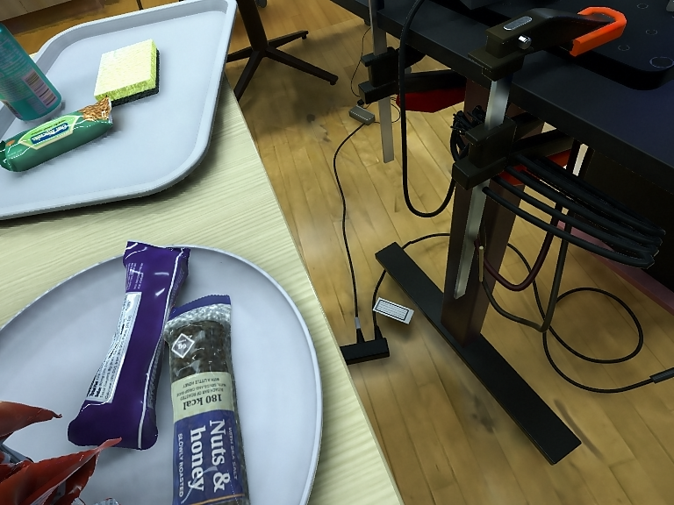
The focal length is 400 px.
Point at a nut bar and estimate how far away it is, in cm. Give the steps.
Pixel: (197, 425)
Opposite edges: (173, 402), (236, 399)
Span in the image = √((236 − 173)² + (402 − 399)²) = 63 px
True span ≈ 3.7 cm
Distance from the camera = focal length × true span ÷ span in the image = 400 × 3.7 ÷ 63 = 23.5 cm
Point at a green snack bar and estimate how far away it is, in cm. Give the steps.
Pixel: (30, 155)
Opposite edges: (50, 121), (64, 153)
Span in the image = √((64 − 50)² + (153 − 121)²) = 35 px
True span ≈ 3.9 cm
Distance from the camera = focal length × true span ÷ span in the image = 400 × 3.9 ÷ 35 = 44.6 cm
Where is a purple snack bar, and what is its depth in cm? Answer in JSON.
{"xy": [147, 299], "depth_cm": 26.8}
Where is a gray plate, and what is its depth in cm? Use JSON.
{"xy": [288, 474], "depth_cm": 21.8}
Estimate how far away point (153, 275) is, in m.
0.28
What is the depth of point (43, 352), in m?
0.30
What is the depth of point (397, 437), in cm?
87.8
